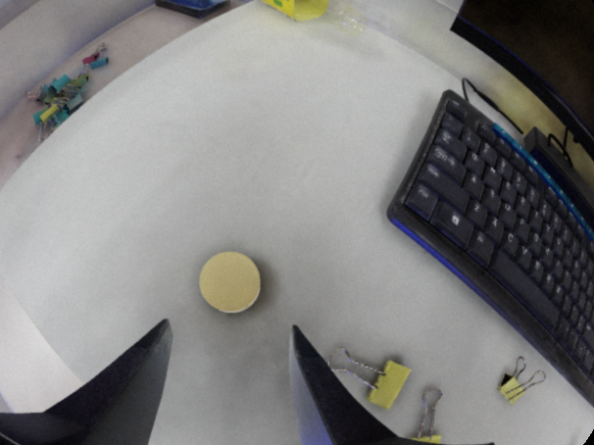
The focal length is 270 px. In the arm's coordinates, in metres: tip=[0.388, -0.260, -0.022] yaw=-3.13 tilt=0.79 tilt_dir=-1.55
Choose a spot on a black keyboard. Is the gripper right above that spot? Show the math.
Black keyboard: pixel (515, 229)
Going straight down, the gripper lands at: (234, 333)
Gap right in the picture ≈ 0.199 m
Gap up in the picture ≈ 0.054 m
Picture right, in the arm's axes = (cos(yaw), sin(yaw)) = (cos(-3.13), sin(-3.13)) = (-1.000, -0.012)
Picture up, in the arm's axes = (-sin(yaw), cos(yaw)) = (0.012, -1.000)
Move = gap right × picture right + gap up × picture up = 0.199 × (-1.000, -0.012) + 0.054 × (0.012, -1.000) = (-0.198, -0.056) m
Target = tip + move = (0.388, -0.260) + (-0.198, -0.056) = (0.190, -0.316) m
Length of the move = √((-0.198)² + (-0.056)²) = 0.206 m
Lined up (within 0.02 m)? 0.206 ≥ 0.02, so no
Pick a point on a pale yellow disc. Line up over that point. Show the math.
Pale yellow disc: pixel (233, 293)
Going straight down, the gripper lands at: (234, 333)
Gap right in the picture ≈ -0.001 m
Gap up in the picture ≈ 0.021 m
Picture right, in the arm's axes = (cos(yaw), sin(yaw)) = (cos(-3.13), sin(-3.13)) = (-1.000, -0.012)
Picture up, in the arm's axes = (-sin(yaw), cos(yaw)) = (0.012, -1.000)
Move = gap right × picture right + gap up × picture up = -0.001 × (-1.000, -0.012) + 0.021 × (0.012, -1.000) = (0.001, -0.021) m
Target = tip + move = (0.388, -0.260) + (0.001, -0.021) = (0.389, -0.281) m
Length of the move = √(0.001² + (-0.021)²) = 0.021 m
Lined up to begin with (within 0.02 m)? 0.021 ≥ 0.02, so no
